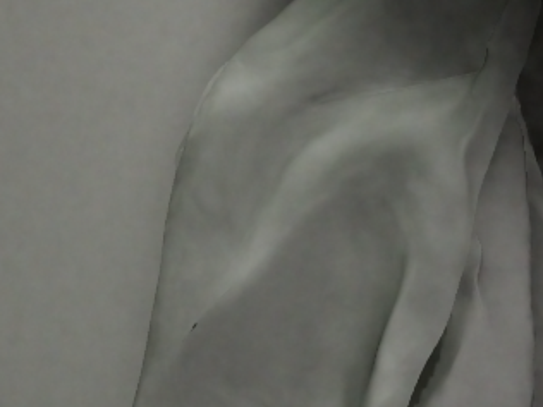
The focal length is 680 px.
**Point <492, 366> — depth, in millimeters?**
128 millimeters

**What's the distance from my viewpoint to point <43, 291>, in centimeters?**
24.4 centimeters

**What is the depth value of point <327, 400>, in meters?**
0.152 meters

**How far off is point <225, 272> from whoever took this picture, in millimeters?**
172 millimeters

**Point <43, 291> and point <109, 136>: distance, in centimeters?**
5.8 centimeters

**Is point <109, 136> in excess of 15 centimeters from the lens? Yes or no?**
Yes

